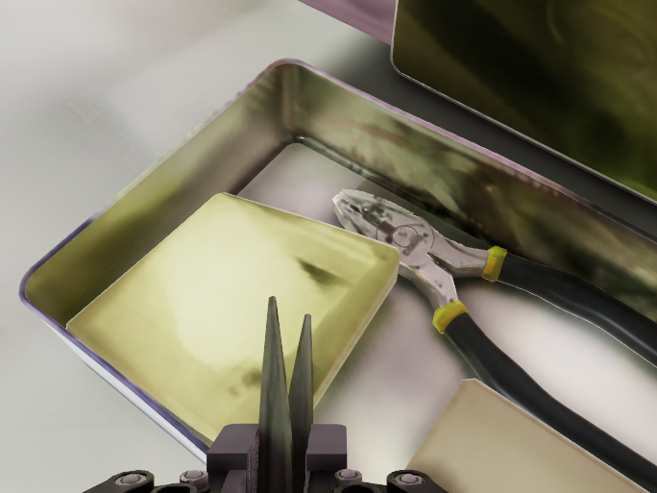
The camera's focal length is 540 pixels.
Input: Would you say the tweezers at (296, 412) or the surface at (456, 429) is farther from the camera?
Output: The surface at (456, 429) is further.
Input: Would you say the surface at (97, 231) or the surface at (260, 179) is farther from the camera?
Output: The surface at (260, 179) is further.
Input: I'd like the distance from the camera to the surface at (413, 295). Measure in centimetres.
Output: Depth: 21.6 centimeters.
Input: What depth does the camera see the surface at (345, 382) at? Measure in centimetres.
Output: The surface at (345, 382) sits about 19.8 centimeters away.
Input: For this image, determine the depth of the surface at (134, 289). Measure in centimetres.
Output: The depth is 19.4 centimeters.
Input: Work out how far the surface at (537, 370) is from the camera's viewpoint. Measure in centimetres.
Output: 19.8 centimeters from the camera.
